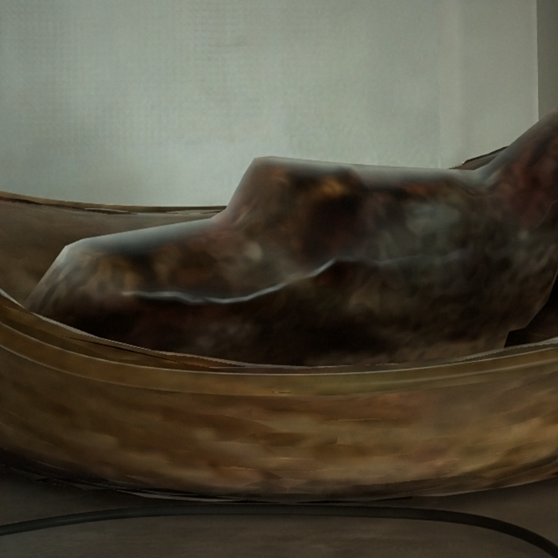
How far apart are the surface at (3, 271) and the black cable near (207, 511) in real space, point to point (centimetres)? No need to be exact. 22
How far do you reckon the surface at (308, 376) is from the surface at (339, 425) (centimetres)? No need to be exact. 6
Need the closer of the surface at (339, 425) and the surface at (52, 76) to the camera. surface at (339, 425)
